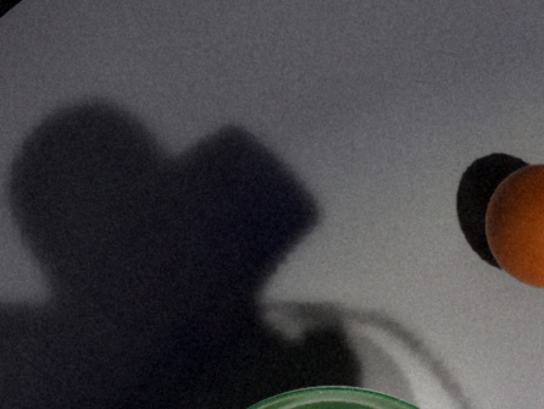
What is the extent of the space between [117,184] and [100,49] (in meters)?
0.115

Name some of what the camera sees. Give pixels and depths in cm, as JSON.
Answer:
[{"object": "orange", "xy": [536, 230], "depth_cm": 19.9}]

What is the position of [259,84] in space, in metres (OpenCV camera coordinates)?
(-0.010, -0.082, 0.300)

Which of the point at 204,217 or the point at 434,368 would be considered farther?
the point at 204,217

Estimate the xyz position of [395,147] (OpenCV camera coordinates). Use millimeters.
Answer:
(79, -38, 282)

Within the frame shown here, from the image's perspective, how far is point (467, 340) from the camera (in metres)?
0.251

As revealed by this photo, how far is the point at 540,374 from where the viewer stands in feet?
0.786

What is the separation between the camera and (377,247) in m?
0.269

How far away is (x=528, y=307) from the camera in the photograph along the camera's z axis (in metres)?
0.250

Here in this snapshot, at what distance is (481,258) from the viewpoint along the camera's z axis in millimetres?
261

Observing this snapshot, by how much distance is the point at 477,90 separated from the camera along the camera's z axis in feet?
0.935

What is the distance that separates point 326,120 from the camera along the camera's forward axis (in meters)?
0.290

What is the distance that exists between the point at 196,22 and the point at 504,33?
0.229m

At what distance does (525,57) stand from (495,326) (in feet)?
0.653

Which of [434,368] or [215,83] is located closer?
[434,368]

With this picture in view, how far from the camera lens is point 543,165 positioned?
21.8 centimetres

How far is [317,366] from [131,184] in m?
0.170

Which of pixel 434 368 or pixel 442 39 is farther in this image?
pixel 442 39
